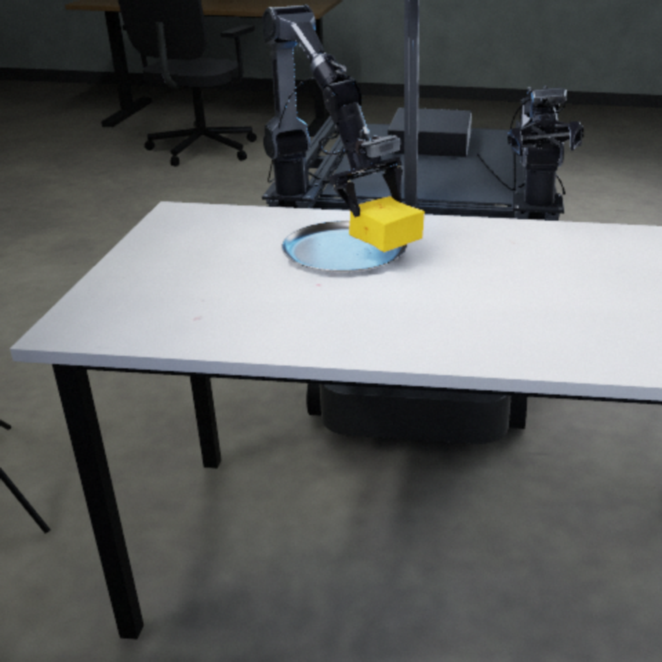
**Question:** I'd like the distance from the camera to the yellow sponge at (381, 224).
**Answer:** 1.60 meters

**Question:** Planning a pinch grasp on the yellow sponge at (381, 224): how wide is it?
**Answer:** 0.13 meters

